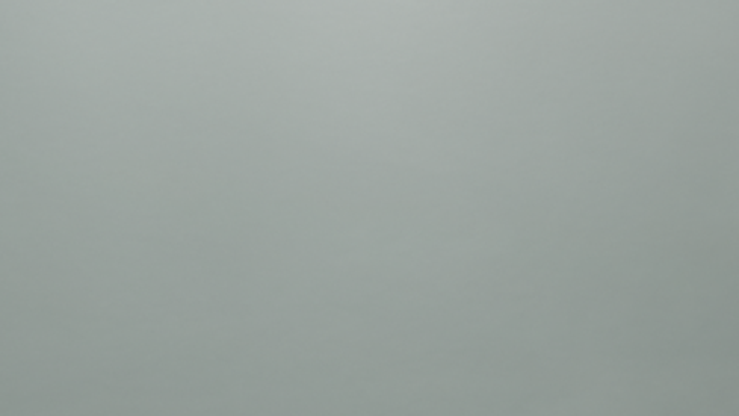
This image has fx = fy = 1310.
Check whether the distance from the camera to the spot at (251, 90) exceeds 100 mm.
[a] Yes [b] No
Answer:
a
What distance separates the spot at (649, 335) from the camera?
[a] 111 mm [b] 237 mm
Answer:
b
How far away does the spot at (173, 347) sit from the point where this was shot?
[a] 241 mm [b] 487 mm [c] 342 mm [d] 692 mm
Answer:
a
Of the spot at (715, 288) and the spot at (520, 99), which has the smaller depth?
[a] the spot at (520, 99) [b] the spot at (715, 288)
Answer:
b
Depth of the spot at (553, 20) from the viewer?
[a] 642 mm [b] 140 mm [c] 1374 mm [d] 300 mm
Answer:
d
